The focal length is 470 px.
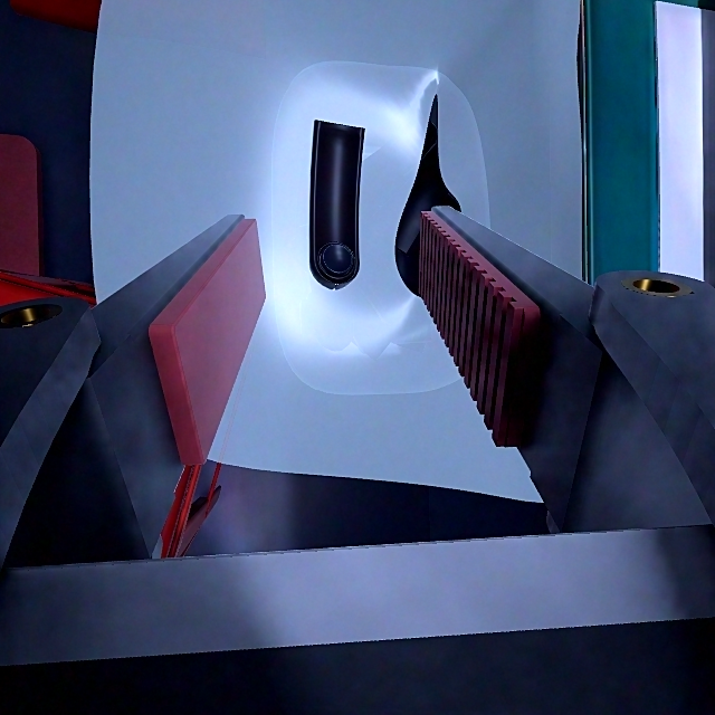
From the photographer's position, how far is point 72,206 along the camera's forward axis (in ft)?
2.73

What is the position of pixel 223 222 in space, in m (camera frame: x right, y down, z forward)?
(-0.031, -0.031, 0.108)

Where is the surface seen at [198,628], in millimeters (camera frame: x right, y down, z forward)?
(-7, 12, 21)

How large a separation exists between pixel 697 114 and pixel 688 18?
4.5 centimetres

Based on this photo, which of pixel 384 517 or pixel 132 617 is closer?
pixel 132 617

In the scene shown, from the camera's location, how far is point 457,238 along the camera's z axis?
0.298 feet

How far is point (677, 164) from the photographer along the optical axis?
221 millimetres

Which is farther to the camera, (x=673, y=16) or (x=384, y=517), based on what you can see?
(x=384, y=517)

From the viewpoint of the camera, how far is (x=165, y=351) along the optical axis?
57mm

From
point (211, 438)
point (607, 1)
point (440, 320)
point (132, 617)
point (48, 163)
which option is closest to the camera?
point (132, 617)

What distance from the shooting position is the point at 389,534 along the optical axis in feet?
3.17

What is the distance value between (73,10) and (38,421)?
1.08m

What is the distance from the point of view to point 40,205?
80.3cm

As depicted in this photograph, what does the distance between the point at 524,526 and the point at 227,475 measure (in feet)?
2.13

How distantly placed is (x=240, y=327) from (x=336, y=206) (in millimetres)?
164

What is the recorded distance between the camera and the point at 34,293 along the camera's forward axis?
415 millimetres

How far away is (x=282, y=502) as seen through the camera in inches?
36.12
